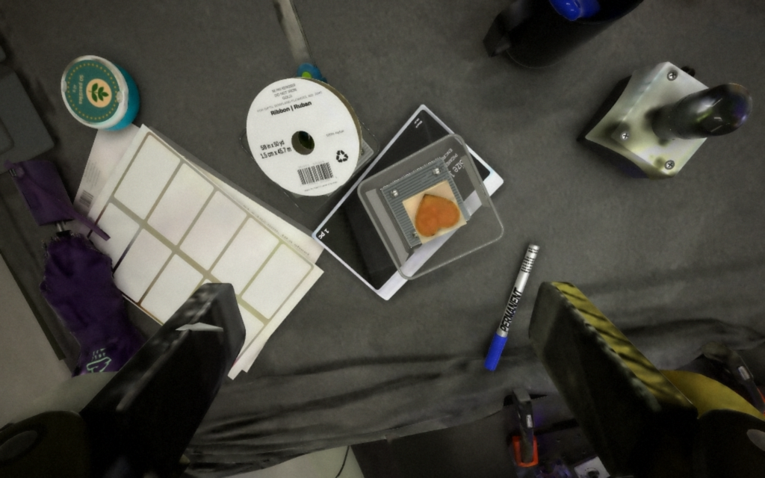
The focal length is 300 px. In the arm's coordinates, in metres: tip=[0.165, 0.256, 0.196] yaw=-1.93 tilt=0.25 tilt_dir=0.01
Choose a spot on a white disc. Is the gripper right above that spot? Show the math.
White disc: at (308, 166)
Going straight down, the gripper lands at: (403, 209)
Gap right in the picture ≈ -0.085 m
Gap up in the picture ≈ 0.045 m
Picture right, in the arm's axes = (cos(yaw), sin(yaw)) = (cos(-1.93), sin(-1.93)) = (-0.352, -0.936)
Picture up, in the arm's axes = (-sin(yaw), cos(yaw)) = (0.936, -0.352)
Move = gap right · picture right + gap up · picture up = -0.085 · (-0.352, -0.936) + 0.045 · (0.936, -0.352) = (0.072, 0.064) m
Goal = tip + move = (0.165, 0.256) + (0.072, 0.064) = (0.237, 0.320) m
Distance to move = √(0.072² + 0.064²) = 0.096 m
Lined up (within 0.02 m)? 0.096 ≥ 0.02, so no
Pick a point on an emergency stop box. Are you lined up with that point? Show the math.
Emergency stop box: at (628, 129)
Going straight down, the gripper lands at: (403, 209)
Gap right in the picture ≈ 0.199 m
Gap up in the picture ≈ 0.077 m
Picture right, in the arm's axes = (cos(yaw), sin(yaw)) = (cos(-1.93), sin(-1.93)) = (-0.352, -0.936)
Picture up, in the arm's axes = (-sin(yaw), cos(yaw)) = (0.936, -0.352)
Move = gap right · picture right + gap up · picture up = 0.199 · (-0.352, -0.936) + 0.077 · (0.936, -0.352) = (0.002, -0.213) m
Goal = tip + move = (0.165, 0.256) + (0.002, -0.213) = (0.167, 0.043) m
Distance to move = √(0.002² + (-0.213)²) = 0.213 m
Lined up (within 0.02 m)? 0.213 ≥ 0.02, so no
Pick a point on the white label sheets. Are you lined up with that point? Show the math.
White label sheets: at (175, 225)
Going straight down, the gripper lands at: (403, 209)
Gap right in the picture ≈ -0.289 m
Gap up in the picture ≈ -0.025 m
Picture right, in the arm's axes = (cos(yaw), sin(yaw)) = (cos(-1.93), sin(-1.93)) = (-0.352, -0.936)
Picture up, in the arm's axes = (-sin(yaw), cos(yaw)) = (0.936, -0.352)
Move = gap right · picture right + gap up · picture up = -0.289 · (-0.352, -0.936) + (-0.025) · (0.936, -0.352) = (0.078, 0.279) m
Goal = tip + move = (0.165, 0.256) + (0.078, 0.279) = (0.243, 0.535) m
Distance to move = √(0.078² + 0.279²) = 0.290 m
Lined up (within 0.02 m)? 0.290 ≥ 0.02, so no
